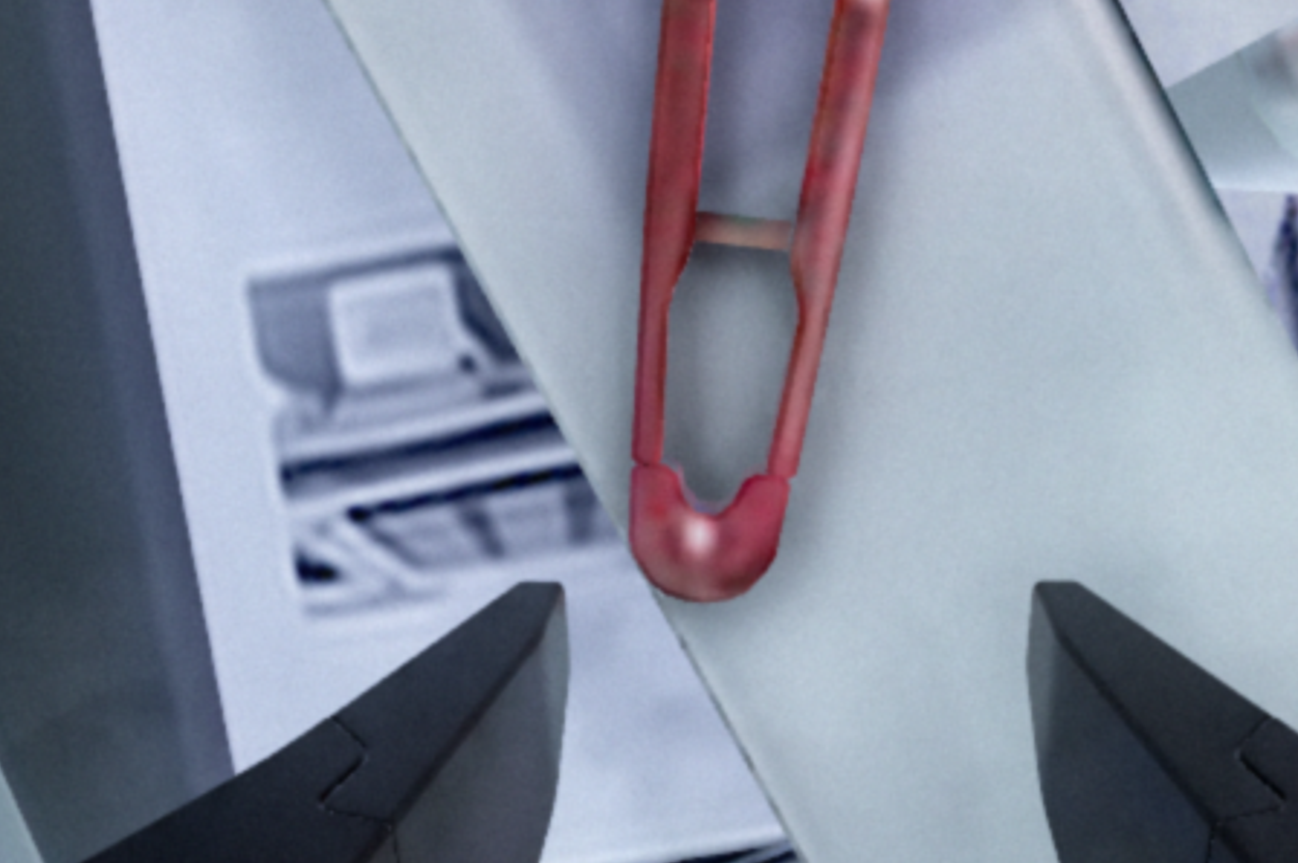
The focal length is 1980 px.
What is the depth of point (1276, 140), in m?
0.229
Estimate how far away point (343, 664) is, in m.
0.370
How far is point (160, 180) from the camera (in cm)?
35.9
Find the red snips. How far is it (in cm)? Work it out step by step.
Location: (702, 537)
Endpoints: (643, 222), (845, 240)
Size in the image = sqrt((845 - 643)^2 + (240 - 222)^2) = 203 px
Actual size: about 2.0 cm
Distance from the camera = focal length * actual size / size in the image = 1980 * 2.0 / 203 = 19.5 cm
